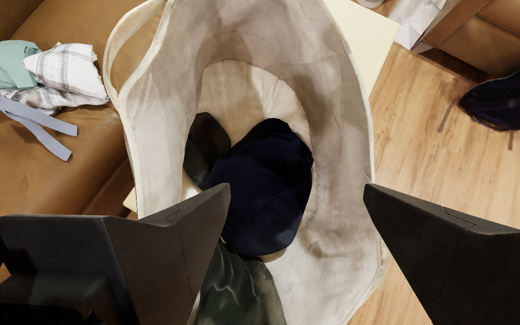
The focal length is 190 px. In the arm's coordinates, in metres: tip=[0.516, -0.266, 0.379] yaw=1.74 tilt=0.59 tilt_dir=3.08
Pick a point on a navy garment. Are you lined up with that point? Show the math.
Navy garment: pixel (284, 158)
Going straight down, the gripper lands at: (260, 204)
Error right in the picture ≈ 0.053 m
Error up in the picture ≈ 0.101 m
Picture right, in the arm's axes = (cos(yaw), sin(yaw)) = (cos(1.74), sin(1.74)) = (-0.168, 0.986)
Picture up, in the arm's axes = (-sin(yaw), cos(yaw)) = (-0.986, -0.168)
Move = error right × picture right + error up × picture up = 0.053 × (-0.168, 0.986) + 0.101 × (-0.986, -0.168) = (-0.108, 0.035) m
Goal = tip + move = (0.516, -0.266) + (-0.108, 0.035) = (0.408, -0.231) m
Distance to move = √((-0.108)² + 0.035²) = 0.114 m
Lined up (within 0.02 m)? 0.114 ≥ 0.02, so no
